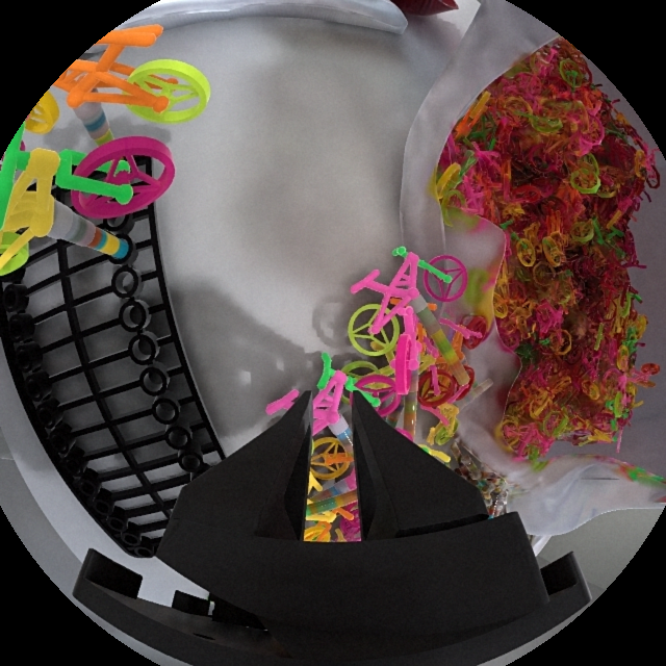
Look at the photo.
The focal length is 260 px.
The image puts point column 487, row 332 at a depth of 198 millimetres.
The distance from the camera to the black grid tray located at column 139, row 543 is 88 millimetres.
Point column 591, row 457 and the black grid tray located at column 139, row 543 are 407 millimetres apart.
